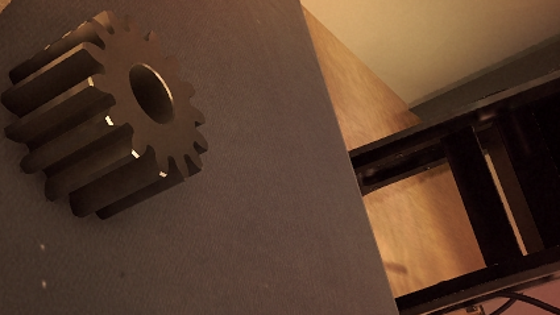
Q1. Guess how far the spot at (359, 291) is from the lens. Report lengths in centimetres.
A1. 29.1

Q2. For this photo, is the spot at (295, 44) or the grey planetary gear seen at (116, 129) closer to the camera?
A2. grey planetary gear seen at (116, 129)

Q3. depth of the spot at (219, 103) relative to the spot at (168, 124), how much more
Report lengths in centimetres.
A3. 9.0

Q4. What distance is there between the spot at (168, 124) and the grey planetary gear seen at (116, 129)? Report lengths in centimetres.
A4. 1.6

Q5. How far is the spot at (95, 223) located from the spot at (359, 291)? Report lengths in centimetres.
A5. 15.7

